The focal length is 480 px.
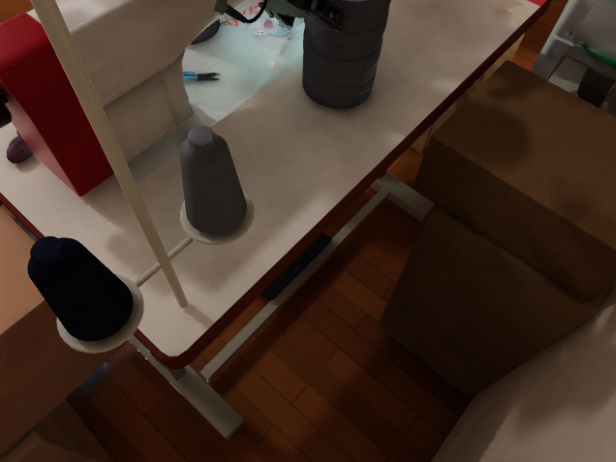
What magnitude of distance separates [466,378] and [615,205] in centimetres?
68.7

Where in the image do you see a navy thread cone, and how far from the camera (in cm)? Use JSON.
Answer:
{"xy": [105, 311], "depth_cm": 43.6}

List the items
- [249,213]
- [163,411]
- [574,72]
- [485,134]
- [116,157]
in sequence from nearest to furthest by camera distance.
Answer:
1. [116,157]
2. [249,213]
3. [485,134]
4. [163,411]
5. [574,72]

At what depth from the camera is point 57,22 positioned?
0.27 metres

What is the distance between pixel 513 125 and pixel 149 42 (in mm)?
590

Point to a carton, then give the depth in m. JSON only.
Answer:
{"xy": [554, 161], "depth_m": 0.782}

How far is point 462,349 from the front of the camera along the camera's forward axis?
1186 mm

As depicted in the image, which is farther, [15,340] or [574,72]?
[574,72]

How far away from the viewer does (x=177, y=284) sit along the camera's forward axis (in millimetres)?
567

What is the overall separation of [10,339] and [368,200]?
1217 millimetres

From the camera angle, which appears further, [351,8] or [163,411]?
[163,411]

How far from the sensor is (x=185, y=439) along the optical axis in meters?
1.26

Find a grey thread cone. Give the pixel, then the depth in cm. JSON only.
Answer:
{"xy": [210, 192], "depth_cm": 47.3}

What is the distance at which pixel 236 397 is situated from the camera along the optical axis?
132.4 cm

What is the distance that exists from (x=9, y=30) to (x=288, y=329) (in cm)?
106.1

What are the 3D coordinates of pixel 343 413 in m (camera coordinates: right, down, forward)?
(0.096, 0.495, 1.314)

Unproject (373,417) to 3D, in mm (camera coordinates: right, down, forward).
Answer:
(177, 507, 1311)

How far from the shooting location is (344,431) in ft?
4.23

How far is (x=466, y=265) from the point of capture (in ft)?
3.12

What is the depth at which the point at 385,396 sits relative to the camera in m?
1.34
